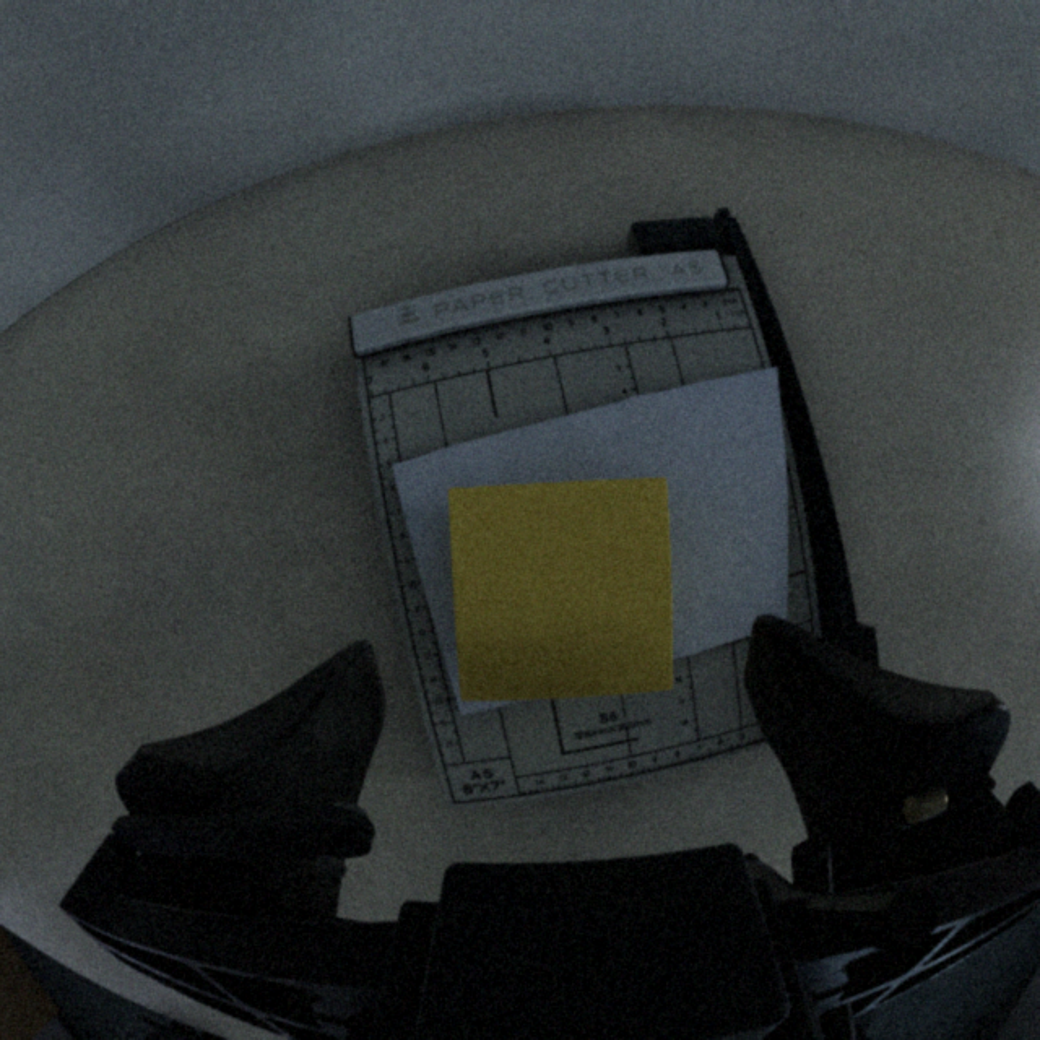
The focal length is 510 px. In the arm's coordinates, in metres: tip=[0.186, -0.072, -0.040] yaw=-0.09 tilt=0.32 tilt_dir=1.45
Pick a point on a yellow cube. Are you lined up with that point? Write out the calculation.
Yellow cube: at (606, 628)
Going straight down, the gripper lands at: (562, 652)
Gap right in the image ≈ 0.012 m
Gap up in the image ≈ 0.006 m
Image right, in the arm's axes = (cos(yaw), sin(yaw)) = (cos(-0.09), sin(-0.09)) = (0.996, -0.090)
Image up, in the arm's axes = (-sin(yaw), cos(yaw)) = (0.090, 0.996)
Move = gap right × image right + gap up × image up = 0.012 × (0.996, -0.090) + 0.006 × (0.090, 0.996) = (0.012, 0.005) m
Goal = tip + move = (0.186, -0.072) + (0.012, 0.005) = (0.198, -0.067) m
Distance to move = √(0.012² + 0.005²) = 0.013 m
Lined up (within 0.02 m)? 0.013 < 0.02, so yes
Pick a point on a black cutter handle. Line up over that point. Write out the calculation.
Black cutter handle: at (842, 606)
Going straight down, the gripper lands at: (562, 652)
Gap right in the image ≈ 0.123 m
Gap up in the image ≈ -0.007 m (measured parallel to the ground, though from here the point appears above the landing spot)
Image right, in the arm's axes = (cos(yaw), sin(yaw)) = (cos(-0.09), sin(-0.09)) = (0.996, -0.090)
Image up, in the arm's axes = (-sin(yaw), cos(yaw)) = (0.090, 0.996)
Move = gap right × image right + gap up × image up = 0.123 × (0.996, -0.090) + (-0.007) × (0.090, 0.996) = (0.122, -0.018) m
Goal = tip + move = (0.186, -0.072) + (0.122, -0.018) = (0.308, -0.090) m
Distance to move = √(0.122² + (-0.018)²) = 0.123 m
Lined up before the move (within 0.02 m)? 0.123 ≥ 0.02, so no
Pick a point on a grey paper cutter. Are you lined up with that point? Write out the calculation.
Grey paper cutter: at (657, 322)
Going straight down, the gripper lands at: (562, 652)
Gap right in the image ≈ 0.049 m
Gap up in the image ≈ 0.118 m
Image right, in the arm's axes = (cos(yaw), sin(yaw)) = (cos(-0.09), sin(-0.09)) = (0.996, -0.090)
Image up, in the arm's axes = (-sin(yaw), cos(yaw)) = (0.090, 0.996)
Move = gap right × image right + gap up × image up = 0.049 × (0.996, -0.090) + 0.118 × (0.090, 0.996) = (0.059, 0.113) m
Goal = tip + move = (0.186, -0.072) + (0.059, 0.113) = (0.245, 0.041) m
Distance to move = √(0.059² + 0.113²) = 0.127 m
Lined up (within 0.02 m)? 0.127 ≥ 0.02, so no
